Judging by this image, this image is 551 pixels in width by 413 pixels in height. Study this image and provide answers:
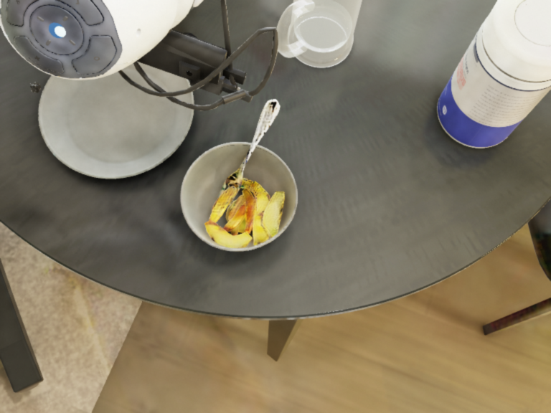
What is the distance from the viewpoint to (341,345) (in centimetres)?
148.5

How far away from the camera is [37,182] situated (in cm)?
79.2

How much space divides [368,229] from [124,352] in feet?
2.894

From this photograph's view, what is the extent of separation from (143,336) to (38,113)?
80.3 centimetres

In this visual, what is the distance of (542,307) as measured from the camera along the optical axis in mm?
1206

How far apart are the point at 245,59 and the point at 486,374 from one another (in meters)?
1.024

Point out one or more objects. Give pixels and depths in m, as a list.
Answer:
- yellow food slices (264, 224): 0.740 m
- silver utensil (263, 123): 0.734 m

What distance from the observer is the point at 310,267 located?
76.9 cm

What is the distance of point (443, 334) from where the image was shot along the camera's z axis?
1.503 m

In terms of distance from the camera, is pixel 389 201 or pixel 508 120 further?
pixel 389 201

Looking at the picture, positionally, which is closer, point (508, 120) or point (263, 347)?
point (508, 120)

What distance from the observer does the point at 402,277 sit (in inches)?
30.27

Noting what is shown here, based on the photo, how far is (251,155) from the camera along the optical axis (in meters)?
0.765

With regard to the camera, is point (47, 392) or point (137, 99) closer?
point (137, 99)

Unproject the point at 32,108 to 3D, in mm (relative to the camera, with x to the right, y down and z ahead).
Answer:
(-327, -132, 826)

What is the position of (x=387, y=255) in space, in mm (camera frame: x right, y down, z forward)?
(141, 62, 778)

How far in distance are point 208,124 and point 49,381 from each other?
2.967 ft

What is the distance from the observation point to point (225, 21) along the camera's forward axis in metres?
0.533
